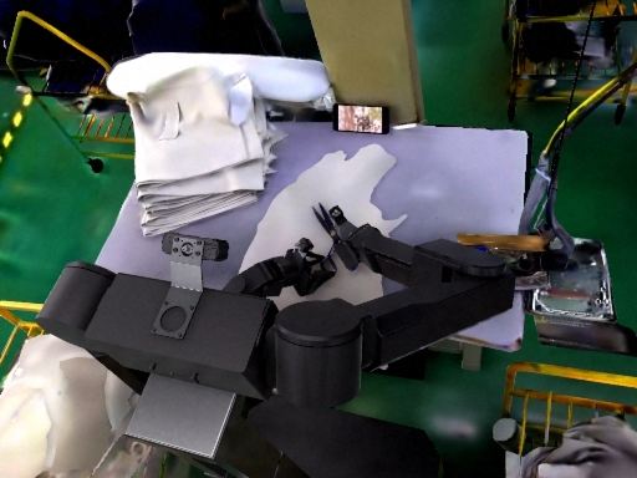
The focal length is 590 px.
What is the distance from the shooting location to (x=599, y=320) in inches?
48.95

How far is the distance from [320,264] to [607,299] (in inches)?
25.37

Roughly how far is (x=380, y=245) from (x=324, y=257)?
289mm

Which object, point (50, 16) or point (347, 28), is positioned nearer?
point (347, 28)

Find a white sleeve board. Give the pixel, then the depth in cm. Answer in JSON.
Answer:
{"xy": [182, 69], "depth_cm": 170.6}

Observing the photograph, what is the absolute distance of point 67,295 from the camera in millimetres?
902

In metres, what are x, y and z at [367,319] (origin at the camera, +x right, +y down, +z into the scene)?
(0.067, 0.110, 0.809)

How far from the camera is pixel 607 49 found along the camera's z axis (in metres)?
2.182

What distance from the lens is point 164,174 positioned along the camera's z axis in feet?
5.295

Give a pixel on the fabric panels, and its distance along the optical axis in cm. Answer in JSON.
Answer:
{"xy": [249, 172], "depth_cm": 162.4}

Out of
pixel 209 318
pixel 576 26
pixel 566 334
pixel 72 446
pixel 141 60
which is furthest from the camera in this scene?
pixel 576 26

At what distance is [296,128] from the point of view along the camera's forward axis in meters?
1.742

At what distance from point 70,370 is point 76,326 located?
2.798 ft

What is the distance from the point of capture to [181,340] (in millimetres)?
815

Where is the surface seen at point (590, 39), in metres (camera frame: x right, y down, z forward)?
(1.000, -0.734, 2.173)

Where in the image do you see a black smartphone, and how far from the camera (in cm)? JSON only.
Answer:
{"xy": [346, 118], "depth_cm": 166.9}

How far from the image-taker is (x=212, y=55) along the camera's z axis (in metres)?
1.676

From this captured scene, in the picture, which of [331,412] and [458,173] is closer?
[458,173]

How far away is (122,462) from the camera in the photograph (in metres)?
1.826

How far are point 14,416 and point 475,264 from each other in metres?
1.307
